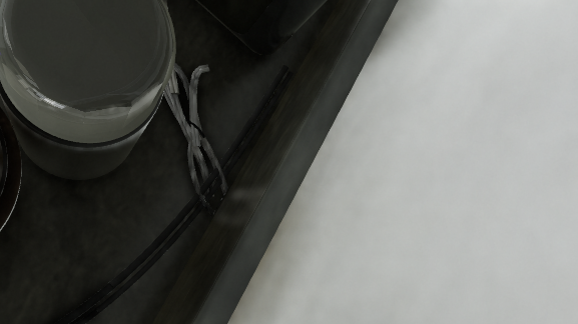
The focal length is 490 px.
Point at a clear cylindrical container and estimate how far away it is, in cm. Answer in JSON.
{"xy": [53, 159], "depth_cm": 29.4}
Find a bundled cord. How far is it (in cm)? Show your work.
Position in the image: (196, 131)
Edges: (185, 74), (207, 210)
Size in the image = sqrt((207 - 185)^2 + (210 - 74)^2) = 138 px
Physical size ≈ 11.4 cm
Distance = focal length * physical size / size in the image = 490 * 11.4 / 138 = 40.5 cm
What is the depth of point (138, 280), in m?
0.376
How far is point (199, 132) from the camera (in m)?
0.394
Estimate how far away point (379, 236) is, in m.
0.202
